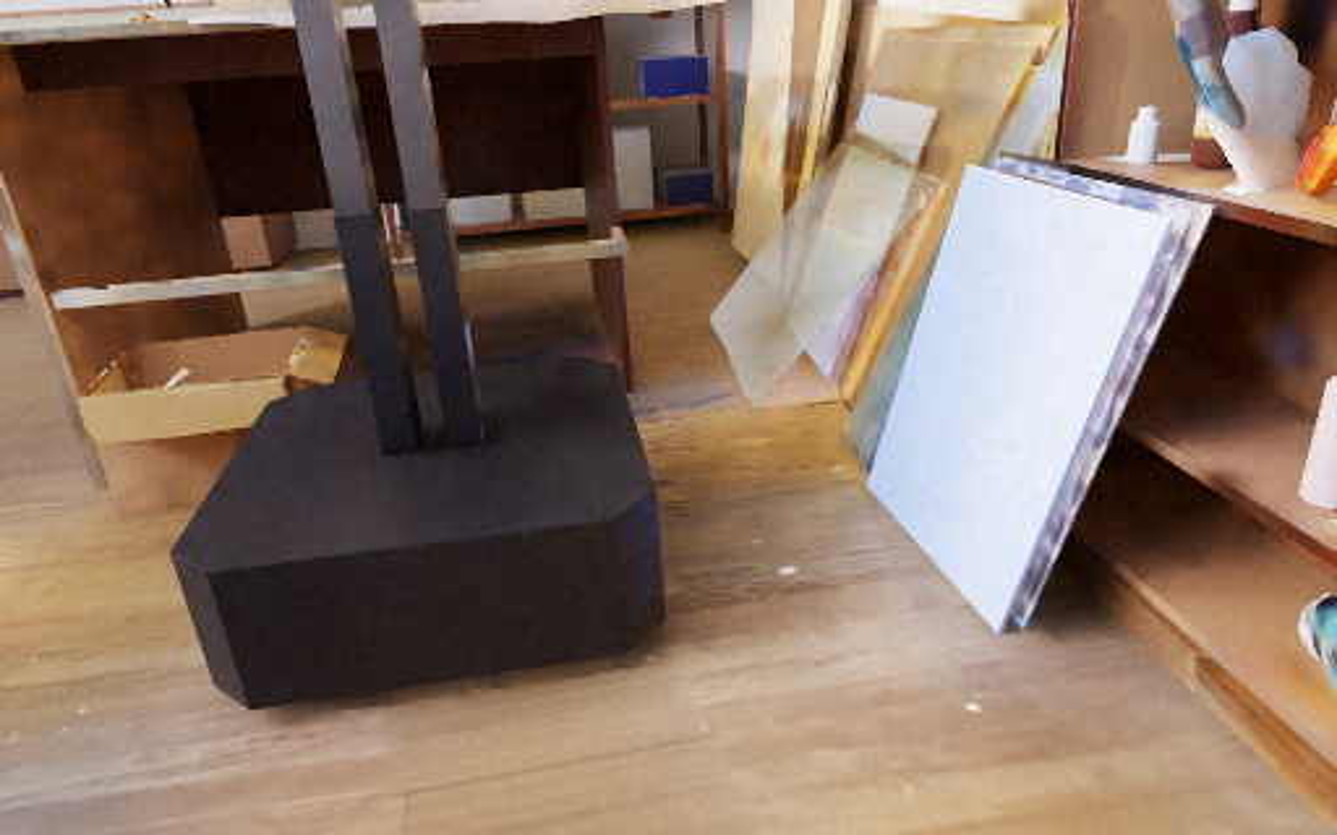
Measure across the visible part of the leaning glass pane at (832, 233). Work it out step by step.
Actual size ≈ 60.3 cm
Opposite edges: (729, 362), (890, 162)
Size in the image = √((890 − 729)² + (362 − 162)²) = 257 px
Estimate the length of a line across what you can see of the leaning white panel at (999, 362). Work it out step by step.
Actual size ≈ 56.9 cm
Opposite edges: (922, 547), (1071, 193)
Size in the image = √((1071 − 922)² + (547 − 193)²) = 384 px
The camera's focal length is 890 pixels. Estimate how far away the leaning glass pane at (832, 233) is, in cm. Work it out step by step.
Distance = focal length × actual size / size in the image = 890 × 60.3 / 257 = 208.8 cm
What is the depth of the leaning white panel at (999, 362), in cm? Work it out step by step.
Distance = focal length × actual size / size in the image = 890 × 56.9 / 384 = 131.9 cm
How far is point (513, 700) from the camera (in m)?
1.162
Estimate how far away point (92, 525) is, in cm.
166.3
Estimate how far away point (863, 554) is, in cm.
142.7
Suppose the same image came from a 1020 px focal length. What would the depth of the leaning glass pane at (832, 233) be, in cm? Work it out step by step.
Distance = focal length × actual size / size in the image = 1020 × 60.3 / 257 = 239.3 cm
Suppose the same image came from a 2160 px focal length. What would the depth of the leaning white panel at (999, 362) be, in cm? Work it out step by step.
Distance = focal length × actual size / size in the image = 2160 × 56.9 / 384 = 320.1 cm
